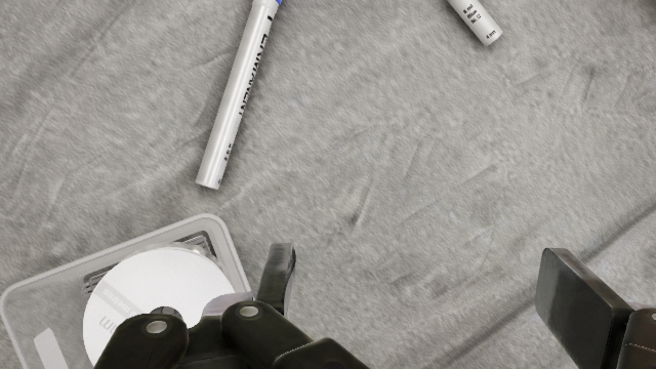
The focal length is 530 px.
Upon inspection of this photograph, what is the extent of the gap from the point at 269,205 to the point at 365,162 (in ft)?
0.222

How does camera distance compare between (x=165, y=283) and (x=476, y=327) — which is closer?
(x=165, y=283)

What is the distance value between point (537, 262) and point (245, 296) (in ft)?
0.939

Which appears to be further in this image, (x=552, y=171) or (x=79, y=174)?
(x=552, y=171)

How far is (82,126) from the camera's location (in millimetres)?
306

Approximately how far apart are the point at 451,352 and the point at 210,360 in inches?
10.91

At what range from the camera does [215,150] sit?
0.306 meters

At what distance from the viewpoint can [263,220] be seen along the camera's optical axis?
328mm

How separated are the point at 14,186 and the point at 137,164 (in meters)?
0.068

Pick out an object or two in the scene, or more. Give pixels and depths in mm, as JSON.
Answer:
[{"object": "white pen", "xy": [232, 119], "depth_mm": 308}]

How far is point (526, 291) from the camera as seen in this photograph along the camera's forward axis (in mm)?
365

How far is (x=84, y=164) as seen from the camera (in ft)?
1.010

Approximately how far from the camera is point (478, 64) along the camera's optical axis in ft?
1.163

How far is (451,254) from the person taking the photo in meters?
0.352

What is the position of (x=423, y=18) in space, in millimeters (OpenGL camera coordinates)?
(63, 109, -347)

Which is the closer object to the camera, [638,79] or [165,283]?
[165,283]

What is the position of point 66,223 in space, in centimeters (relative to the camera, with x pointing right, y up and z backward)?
(-15.2, -2.3, -30.6)

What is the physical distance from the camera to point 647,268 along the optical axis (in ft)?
1.259
